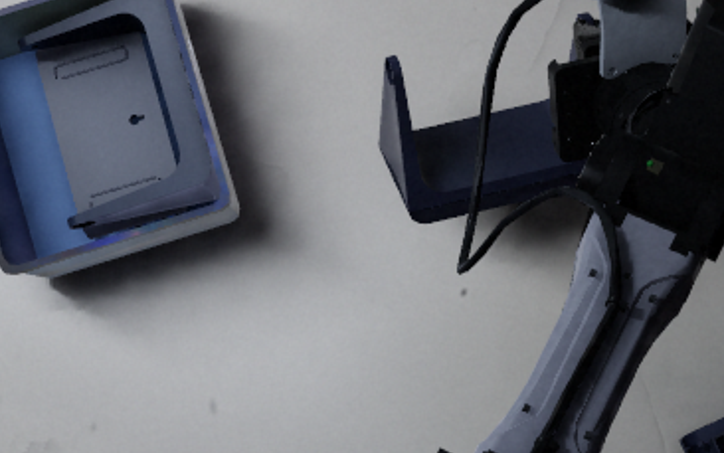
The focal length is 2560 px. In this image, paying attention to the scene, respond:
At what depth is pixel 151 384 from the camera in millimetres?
1732

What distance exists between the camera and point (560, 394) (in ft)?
4.233

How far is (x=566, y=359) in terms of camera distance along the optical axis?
130.3 centimetres

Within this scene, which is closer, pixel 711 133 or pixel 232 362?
pixel 711 133

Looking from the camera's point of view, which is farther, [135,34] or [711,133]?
[135,34]

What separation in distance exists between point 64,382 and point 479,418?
0.283 metres

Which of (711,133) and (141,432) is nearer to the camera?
(711,133)

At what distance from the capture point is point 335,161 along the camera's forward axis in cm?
174.0

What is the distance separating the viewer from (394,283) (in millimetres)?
1724

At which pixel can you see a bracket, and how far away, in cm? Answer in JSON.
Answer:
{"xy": [410, 153], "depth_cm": 160.2}

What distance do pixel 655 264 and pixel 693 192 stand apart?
0.174 feet

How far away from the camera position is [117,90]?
5.738 ft

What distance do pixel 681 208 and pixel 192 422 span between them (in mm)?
479

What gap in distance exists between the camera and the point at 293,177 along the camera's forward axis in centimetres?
174.1

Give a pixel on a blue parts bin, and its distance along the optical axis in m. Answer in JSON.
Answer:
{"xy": [18, 131], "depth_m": 1.763}

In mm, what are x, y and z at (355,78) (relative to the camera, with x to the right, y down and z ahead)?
(-5, -101, 1746)

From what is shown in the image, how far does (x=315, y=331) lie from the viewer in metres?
1.725

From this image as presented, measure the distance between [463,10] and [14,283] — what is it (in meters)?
0.358

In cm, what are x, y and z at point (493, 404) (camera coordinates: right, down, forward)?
(8.8, 11.9, 170.6)
